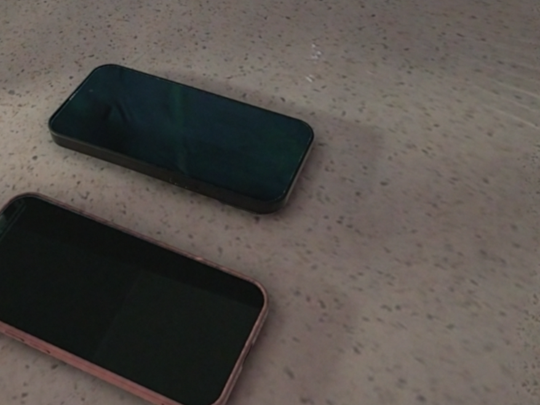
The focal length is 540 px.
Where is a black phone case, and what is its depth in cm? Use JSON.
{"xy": [59, 138], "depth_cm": 31.4}
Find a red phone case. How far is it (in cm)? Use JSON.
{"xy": [115, 380], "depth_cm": 23.5}
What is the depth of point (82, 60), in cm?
36.8
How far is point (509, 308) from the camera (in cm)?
27.2
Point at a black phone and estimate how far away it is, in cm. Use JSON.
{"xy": [194, 138], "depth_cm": 31.6}
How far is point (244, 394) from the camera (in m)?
0.244
